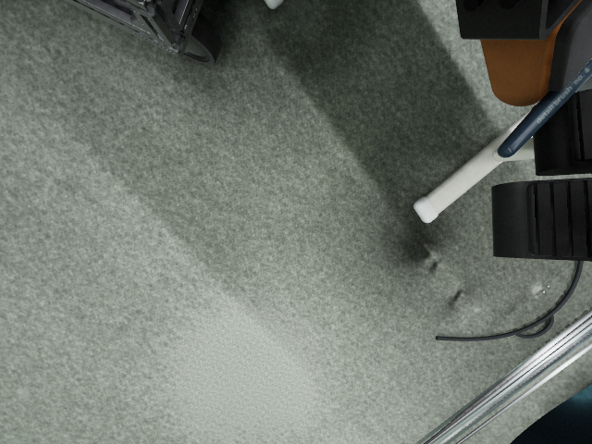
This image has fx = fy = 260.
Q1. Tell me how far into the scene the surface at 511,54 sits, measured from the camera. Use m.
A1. Depth: 0.074 meters.

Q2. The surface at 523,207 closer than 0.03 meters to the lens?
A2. No

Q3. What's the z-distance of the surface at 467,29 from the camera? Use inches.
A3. Close to 2.8 inches.

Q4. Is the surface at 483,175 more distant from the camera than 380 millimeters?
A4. Yes

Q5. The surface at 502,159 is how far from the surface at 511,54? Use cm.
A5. 80.9 centimeters or so.

